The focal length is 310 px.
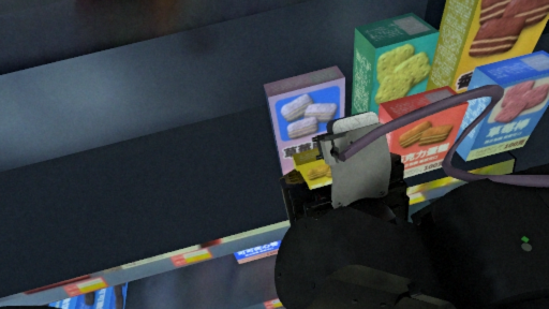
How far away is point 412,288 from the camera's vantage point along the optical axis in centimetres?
17.3

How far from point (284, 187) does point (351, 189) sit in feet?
0.232

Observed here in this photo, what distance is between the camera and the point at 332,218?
0.177 metres

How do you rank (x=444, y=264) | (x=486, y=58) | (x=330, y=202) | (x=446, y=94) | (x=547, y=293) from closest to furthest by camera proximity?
(x=547, y=293), (x=444, y=264), (x=330, y=202), (x=446, y=94), (x=486, y=58)

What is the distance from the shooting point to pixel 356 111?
1.486 ft

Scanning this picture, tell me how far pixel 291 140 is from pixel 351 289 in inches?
9.21

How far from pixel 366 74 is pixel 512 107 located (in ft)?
0.570

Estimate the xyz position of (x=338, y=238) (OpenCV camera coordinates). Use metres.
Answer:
(0.035, 0.046, 0.168)

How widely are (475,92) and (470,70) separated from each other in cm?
26.2

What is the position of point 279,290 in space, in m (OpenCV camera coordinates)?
(0.003, 0.087, 0.197)

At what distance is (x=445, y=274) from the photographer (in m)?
0.193

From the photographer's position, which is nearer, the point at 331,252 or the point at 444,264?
the point at 331,252

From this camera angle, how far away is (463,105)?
34.4 cm

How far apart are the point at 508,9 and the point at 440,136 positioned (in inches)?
6.23

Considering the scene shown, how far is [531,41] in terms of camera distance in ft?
1.267

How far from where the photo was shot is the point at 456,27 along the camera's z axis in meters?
0.372

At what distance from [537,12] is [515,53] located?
0.050 meters

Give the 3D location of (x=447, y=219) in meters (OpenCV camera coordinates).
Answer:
(0.110, 0.041, 0.194)

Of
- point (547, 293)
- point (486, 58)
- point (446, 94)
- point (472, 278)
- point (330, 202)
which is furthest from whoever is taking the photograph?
point (486, 58)

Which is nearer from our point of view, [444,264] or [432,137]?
[444,264]

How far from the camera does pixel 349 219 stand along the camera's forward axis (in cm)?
17.3

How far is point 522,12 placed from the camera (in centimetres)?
35.3
